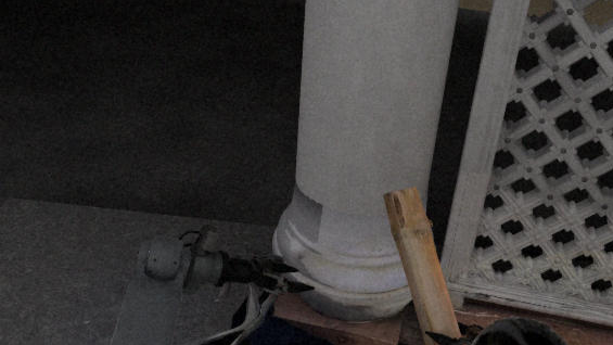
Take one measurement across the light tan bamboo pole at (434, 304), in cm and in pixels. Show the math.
Physical size ≈ 7.8 cm
Opposite edges: (415, 310), (451, 300)
Size in the image = √((451 - 415)² + (310 - 300)²) = 37 px
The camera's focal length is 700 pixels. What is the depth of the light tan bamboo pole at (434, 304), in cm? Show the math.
Depth = focal length × physical size / size in the image = 700 × 7.8 / 37 = 147.6 cm
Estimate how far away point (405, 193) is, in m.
1.464
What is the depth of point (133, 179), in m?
3.060
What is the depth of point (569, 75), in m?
1.665
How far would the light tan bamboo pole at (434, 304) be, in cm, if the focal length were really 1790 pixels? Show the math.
Depth = focal length × physical size / size in the image = 1790 × 7.8 / 37 = 377.4 cm
